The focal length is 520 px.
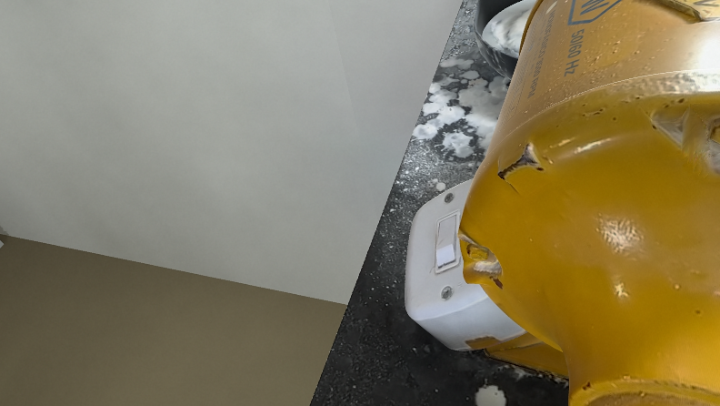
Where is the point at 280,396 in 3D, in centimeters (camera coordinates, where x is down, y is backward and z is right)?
(44.7, -121.6, -18.6)

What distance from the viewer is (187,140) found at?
3.447 ft

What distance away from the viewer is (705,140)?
0.129 meters

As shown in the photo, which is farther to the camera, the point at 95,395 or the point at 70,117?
the point at 95,395

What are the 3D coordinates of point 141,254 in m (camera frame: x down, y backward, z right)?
(0.152, -1.534, -0.651)

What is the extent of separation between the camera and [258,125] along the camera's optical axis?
949mm

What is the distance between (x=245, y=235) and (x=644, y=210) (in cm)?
117.9

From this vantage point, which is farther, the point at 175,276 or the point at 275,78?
the point at 175,276

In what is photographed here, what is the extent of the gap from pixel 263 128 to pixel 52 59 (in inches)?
17.66

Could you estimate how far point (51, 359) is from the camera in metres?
1.394

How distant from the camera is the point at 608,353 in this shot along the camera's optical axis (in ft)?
0.453

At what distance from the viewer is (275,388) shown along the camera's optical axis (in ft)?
4.041

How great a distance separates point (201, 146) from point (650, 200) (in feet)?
3.294

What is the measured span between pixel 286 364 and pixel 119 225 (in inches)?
24.25

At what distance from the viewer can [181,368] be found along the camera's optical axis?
4.295 feet

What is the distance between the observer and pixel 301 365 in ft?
4.134

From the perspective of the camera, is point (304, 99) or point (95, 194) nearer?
point (304, 99)
